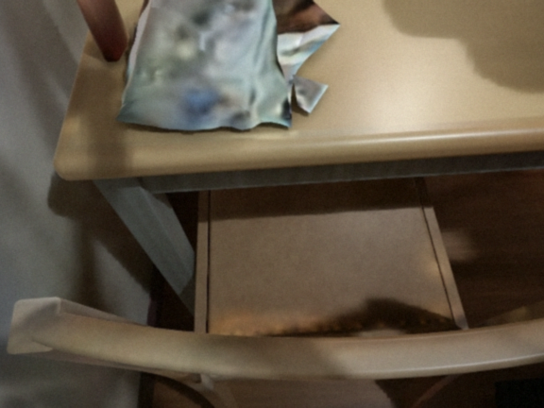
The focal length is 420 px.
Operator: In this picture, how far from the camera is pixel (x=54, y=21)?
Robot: 0.666 m or so.
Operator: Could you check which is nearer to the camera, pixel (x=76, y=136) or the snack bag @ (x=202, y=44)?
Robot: Looks like the snack bag @ (x=202, y=44).
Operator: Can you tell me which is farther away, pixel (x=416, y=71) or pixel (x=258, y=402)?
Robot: Pixel (x=258, y=402) is further away.
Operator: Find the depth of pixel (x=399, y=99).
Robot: Around 0.464 m.
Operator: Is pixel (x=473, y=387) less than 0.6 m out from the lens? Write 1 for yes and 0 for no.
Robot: 0
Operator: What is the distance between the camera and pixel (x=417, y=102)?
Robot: The depth is 0.461 m.
